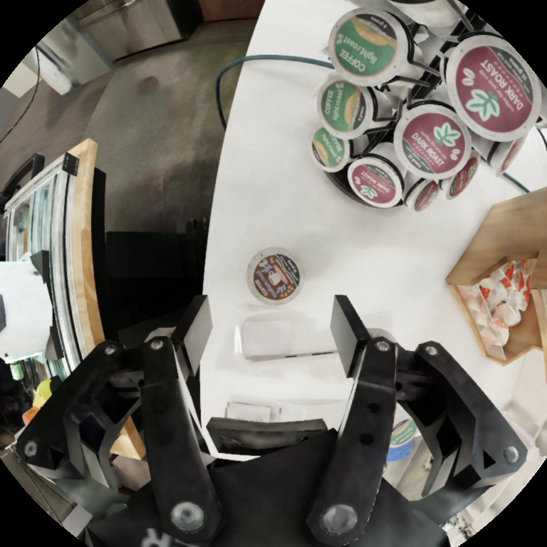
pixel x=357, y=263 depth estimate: 9.4 inches
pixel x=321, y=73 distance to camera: 9.5 inches
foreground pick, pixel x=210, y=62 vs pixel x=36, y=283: Pixel x=36, y=283
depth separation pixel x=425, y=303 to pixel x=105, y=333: 4.2 inches
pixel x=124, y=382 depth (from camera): 2.5 inches
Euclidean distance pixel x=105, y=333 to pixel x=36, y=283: 6.8 inches
